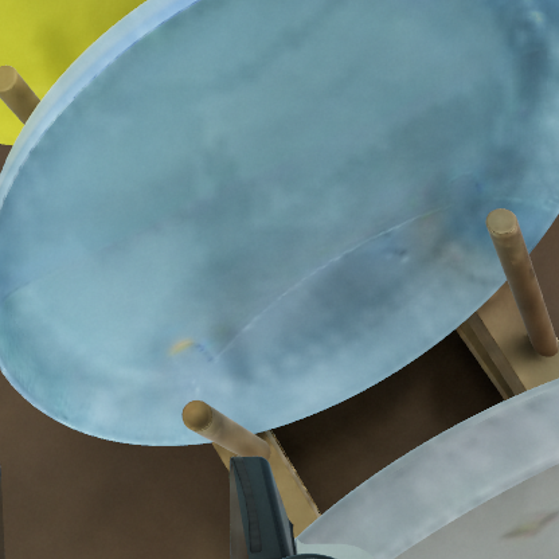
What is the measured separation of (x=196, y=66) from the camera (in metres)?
0.244

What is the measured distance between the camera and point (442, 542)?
0.850 ft

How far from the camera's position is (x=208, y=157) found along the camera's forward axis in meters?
0.268

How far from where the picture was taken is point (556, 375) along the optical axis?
35.2 centimetres

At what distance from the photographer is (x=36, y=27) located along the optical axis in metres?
0.329

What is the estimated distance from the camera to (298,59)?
0.846ft

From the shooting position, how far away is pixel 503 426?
20.8 cm

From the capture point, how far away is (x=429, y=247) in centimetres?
34.4
